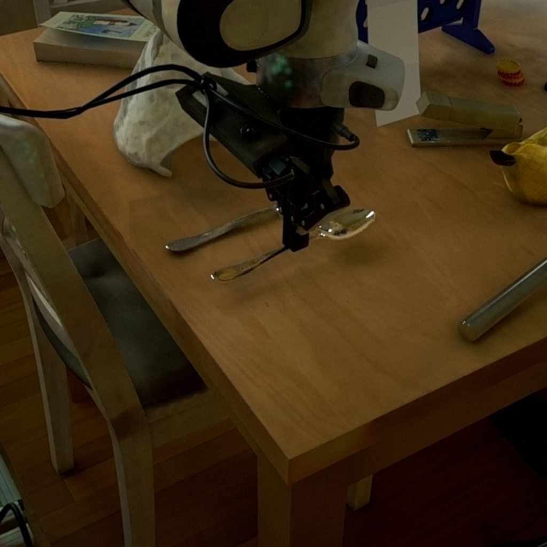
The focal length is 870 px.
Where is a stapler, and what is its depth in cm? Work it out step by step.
Position in the image: (496, 116)
Edge pixels: (464, 98), (465, 146)
Apparent size = sqrt((465 - 464)^2 + (146 - 98)^2) = 48 px
Actual size ≈ 5.8 cm
Depth = focal length * actual size / apparent size = 870 * 5.8 / 48 = 105.1 cm
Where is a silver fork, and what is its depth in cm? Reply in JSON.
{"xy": [183, 242], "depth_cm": 92.3}
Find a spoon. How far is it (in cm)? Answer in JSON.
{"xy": [359, 218], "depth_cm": 93.1}
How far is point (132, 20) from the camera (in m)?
1.297
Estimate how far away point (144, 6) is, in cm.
68.9
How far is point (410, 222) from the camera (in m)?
0.959
